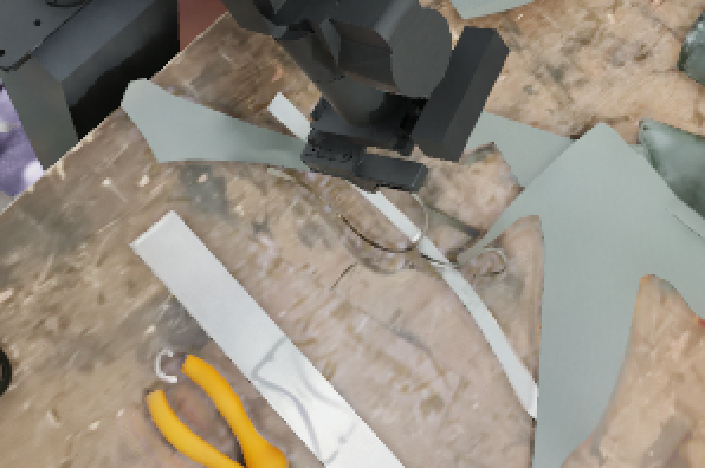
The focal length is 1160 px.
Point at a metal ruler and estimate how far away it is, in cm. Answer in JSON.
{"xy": [322, 436], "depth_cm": 91.1}
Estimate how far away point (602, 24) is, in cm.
106.8
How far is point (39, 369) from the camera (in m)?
0.915
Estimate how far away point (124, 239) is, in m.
0.957
